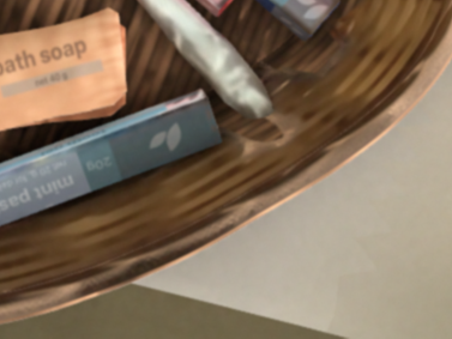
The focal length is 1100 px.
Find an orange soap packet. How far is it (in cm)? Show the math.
Pixel: (88, 58)
Edge pixels: (22, 31), (42, 120)
Size in pixels = √((42 - 22)² + (120 - 31)²) = 91 px
Actual size ≈ 3.9 cm
Distance = focal length · actual size / size in pixels = 1100 · 3.9 / 91 = 47.1 cm
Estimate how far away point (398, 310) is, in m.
0.499
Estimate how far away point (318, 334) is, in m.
1.170
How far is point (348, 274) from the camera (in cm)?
50.0
